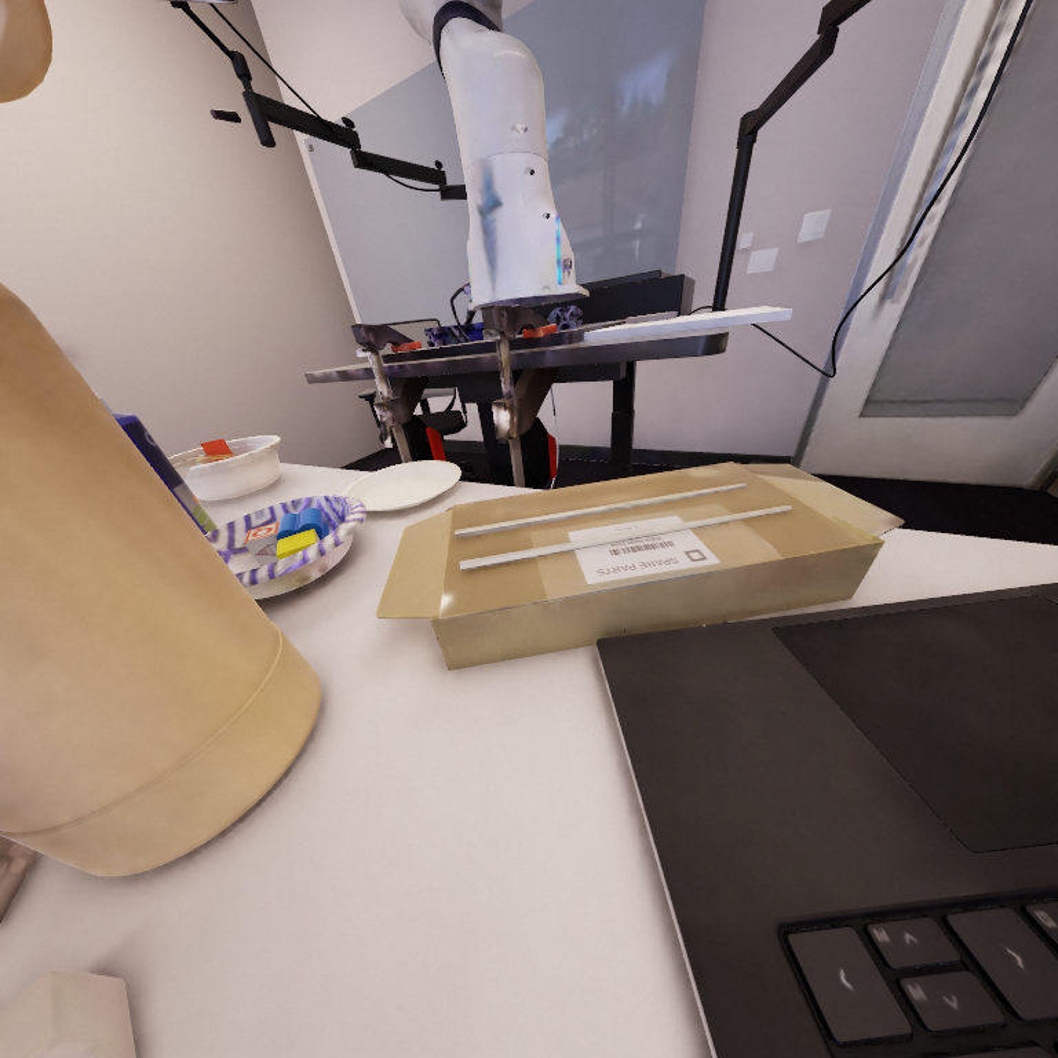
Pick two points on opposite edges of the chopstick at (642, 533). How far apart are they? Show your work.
Physical span: about 21.7 cm
Endpoints: (460, 566), (791, 507)
Span in the image = sqrt((791 - 460)^2 + (566 - 507)^2) = 336 px
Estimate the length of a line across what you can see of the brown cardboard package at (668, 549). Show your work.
Physical span: about 31.7 cm
Endpoints: (380, 600), (886, 511)
Span in the image = sqrt((886 - 380)^2 + (600 - 511)^2) = 514 px
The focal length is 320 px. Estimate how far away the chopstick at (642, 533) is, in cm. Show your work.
Depth = focal length * physical span / span in the image = 320 * 21.7 / 336 = 20.7 cm
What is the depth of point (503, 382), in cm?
34.7
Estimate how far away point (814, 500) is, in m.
0.222
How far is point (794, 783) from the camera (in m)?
0.122
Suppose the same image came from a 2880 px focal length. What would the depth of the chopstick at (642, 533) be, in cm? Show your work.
Depth = focal length * physical span / span in the image = 2880 * 21.7 / 336 = 186.0 cm
